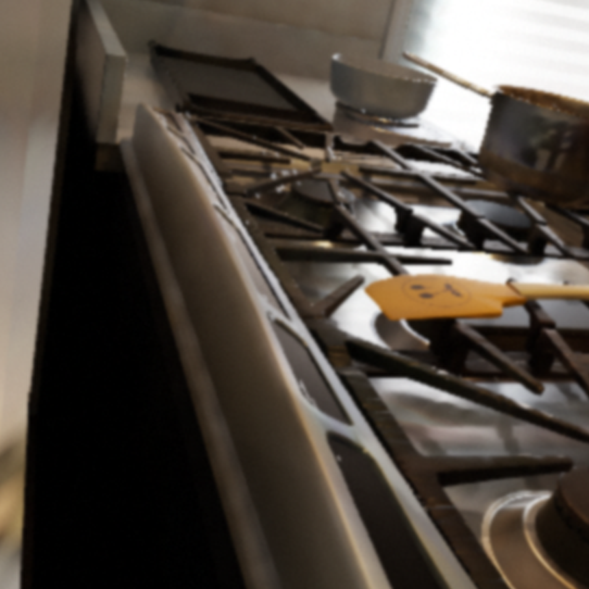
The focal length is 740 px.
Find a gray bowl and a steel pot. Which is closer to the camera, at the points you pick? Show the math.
Gray bowl: at (352, 89), depth: about 113.6 cm
Steel pot: at (547, 158), depth: about 80.4 cm
Depths: 80.4 < 113.6
Answer: steel pot
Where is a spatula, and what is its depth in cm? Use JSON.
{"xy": [430, 289], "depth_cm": 51.6}
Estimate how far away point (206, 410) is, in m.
0.402
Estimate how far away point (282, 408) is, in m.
0.316
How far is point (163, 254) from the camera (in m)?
0.579
